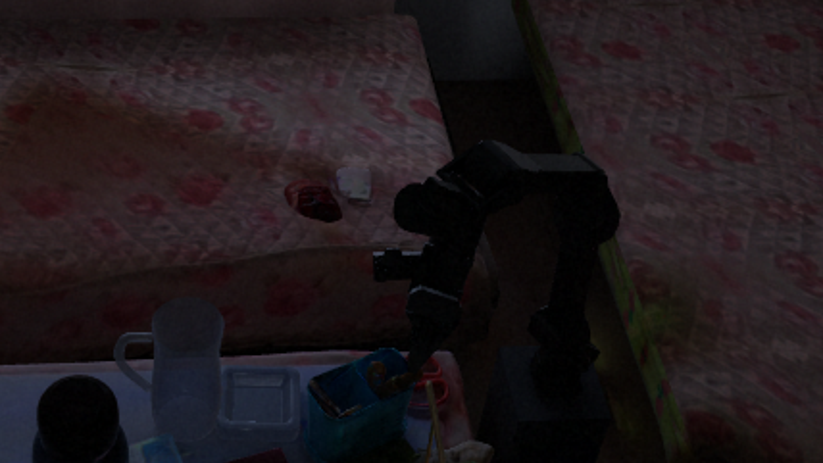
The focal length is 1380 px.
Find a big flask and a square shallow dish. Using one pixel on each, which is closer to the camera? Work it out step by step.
Big flask: pixel (72, 450), depth ≈ 176.7 cm
Square shallow dish: pixel (262, 415), depth ≈ 205.9 cm
Compare the depths: 176.7 < 205.9
Answer: big flask
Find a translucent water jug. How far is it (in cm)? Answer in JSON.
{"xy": [200, 331], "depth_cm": 199.4}
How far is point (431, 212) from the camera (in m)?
1.541
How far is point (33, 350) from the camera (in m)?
2.405
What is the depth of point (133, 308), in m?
2.360
